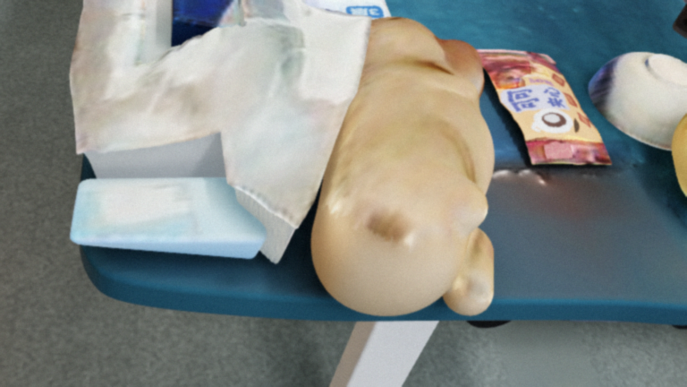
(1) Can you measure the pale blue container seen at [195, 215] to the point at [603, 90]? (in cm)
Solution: 43.4 cm
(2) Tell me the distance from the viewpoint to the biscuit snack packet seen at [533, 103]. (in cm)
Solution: 60.2 cm
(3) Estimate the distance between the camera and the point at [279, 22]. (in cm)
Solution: 46.7 cm
